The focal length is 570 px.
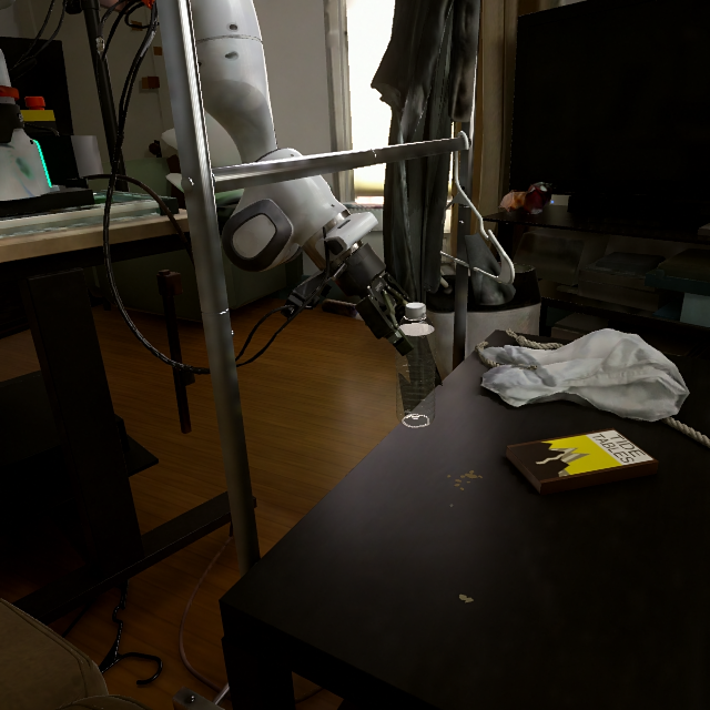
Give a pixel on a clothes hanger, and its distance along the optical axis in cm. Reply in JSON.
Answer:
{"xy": [506, 269], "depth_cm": 92.4}

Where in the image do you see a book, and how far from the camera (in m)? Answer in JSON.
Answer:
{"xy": [553, 465], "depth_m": 0.757}

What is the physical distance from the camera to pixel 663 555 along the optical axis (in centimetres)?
62.4

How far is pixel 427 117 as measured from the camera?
3.231ft

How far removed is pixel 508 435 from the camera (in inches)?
34.21

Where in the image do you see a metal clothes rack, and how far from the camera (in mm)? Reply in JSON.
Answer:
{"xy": [221, 358], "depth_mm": 540}

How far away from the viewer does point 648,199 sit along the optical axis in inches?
73.96

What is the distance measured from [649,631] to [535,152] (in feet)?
6.298

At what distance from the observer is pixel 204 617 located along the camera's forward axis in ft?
3.744

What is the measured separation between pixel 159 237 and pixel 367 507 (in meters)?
0.635

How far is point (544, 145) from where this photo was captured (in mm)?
2085

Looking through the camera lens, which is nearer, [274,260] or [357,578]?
[357,578]

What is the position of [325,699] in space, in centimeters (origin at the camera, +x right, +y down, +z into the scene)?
(-5.0, 58.2, 96.9)

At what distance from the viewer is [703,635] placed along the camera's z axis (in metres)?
0.527

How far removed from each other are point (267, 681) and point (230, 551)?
74.1cm

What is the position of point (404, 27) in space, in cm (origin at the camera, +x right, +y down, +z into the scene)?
(9.2, -61.0, 106.7)

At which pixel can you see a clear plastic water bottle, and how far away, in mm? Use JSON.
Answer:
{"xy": [417, 359], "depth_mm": 851}

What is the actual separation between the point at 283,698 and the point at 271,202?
0.619 meters

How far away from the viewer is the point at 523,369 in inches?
40.36

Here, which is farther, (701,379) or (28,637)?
(701,379)

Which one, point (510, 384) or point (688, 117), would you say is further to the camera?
point (688, 117)
